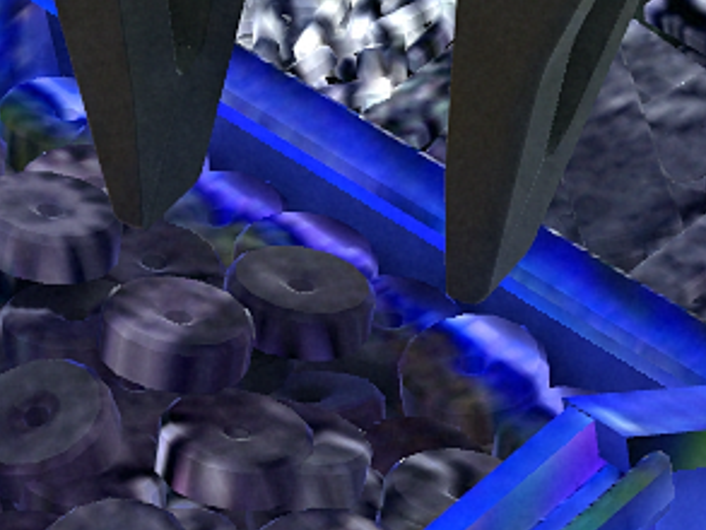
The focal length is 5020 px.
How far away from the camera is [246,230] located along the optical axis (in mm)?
523

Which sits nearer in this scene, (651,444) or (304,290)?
(651,444)

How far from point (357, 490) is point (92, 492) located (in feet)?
0.084

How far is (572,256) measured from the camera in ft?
1.649

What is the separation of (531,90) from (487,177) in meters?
0.013

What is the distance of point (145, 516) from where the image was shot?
1.522 ft

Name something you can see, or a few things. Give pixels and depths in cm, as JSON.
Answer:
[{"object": "dark round bumper", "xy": [155, 328], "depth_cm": 48.4}]

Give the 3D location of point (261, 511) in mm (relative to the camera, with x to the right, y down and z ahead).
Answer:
(-9, 24, 483)

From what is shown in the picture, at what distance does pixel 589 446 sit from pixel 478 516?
0.047ft

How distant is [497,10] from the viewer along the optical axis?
0.441m

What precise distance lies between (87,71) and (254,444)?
1.63 inches

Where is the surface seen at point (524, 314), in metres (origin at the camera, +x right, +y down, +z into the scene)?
(0.017, 0.005, 0.509)

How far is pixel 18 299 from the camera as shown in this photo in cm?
50.3

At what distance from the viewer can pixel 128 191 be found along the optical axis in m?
0.474

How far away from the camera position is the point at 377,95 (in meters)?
0.568

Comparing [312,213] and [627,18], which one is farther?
[312,213]

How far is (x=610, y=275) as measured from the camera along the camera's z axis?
19.69 inches
